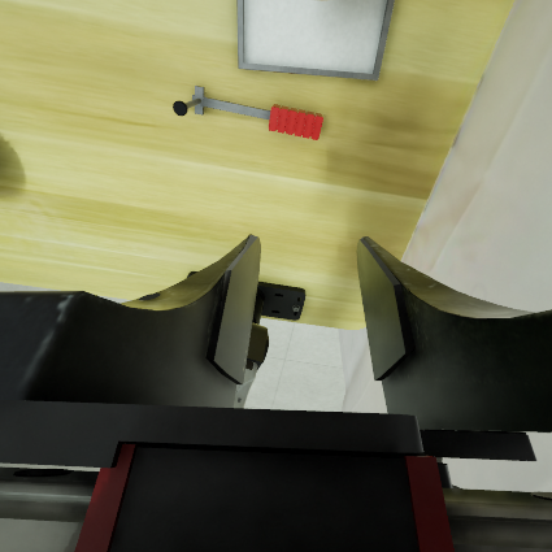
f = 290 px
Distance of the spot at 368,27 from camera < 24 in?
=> yes
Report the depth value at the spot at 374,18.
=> ~9.6 in
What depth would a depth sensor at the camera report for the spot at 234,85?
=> ~11.9 in
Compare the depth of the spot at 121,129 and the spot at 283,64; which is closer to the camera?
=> the spot at 283,64
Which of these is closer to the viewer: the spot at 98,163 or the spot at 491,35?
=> the spot at 491,35
